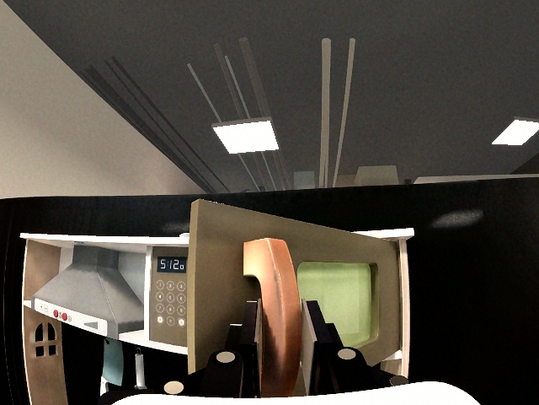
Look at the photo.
| tool tip to the pizza cutter along axis (mm) | 189 |
| up/down move to align with the cleaver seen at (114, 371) (tool frame) (mm; use signs: + is up) | -252 |
| Aim at the pizza cutter image vertical direction | down |
| required lateral move for the pizza cutter | left |
| gripper approach distance the cleaver (mm) | 203 |
| sideways move to the cleaver (mm; positive means right) | -276 |
